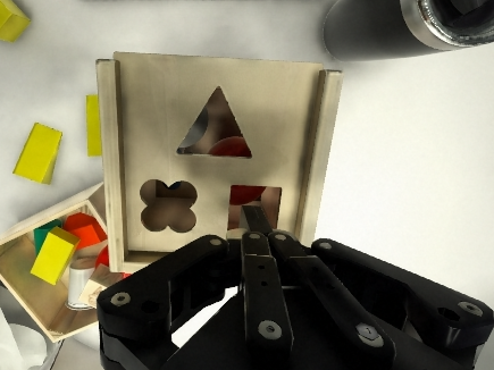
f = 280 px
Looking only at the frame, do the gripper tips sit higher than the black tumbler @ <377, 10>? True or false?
false
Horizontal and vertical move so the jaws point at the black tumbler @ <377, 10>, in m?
0.084 meters to the right; 0.124 meters up
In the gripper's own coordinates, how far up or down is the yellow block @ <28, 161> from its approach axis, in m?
0.004 meters up
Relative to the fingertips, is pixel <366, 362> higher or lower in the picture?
lower
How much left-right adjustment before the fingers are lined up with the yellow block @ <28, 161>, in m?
0.213 meters to the left
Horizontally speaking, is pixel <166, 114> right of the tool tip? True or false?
false
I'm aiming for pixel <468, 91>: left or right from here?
right
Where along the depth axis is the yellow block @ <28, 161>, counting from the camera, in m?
0.301 meters
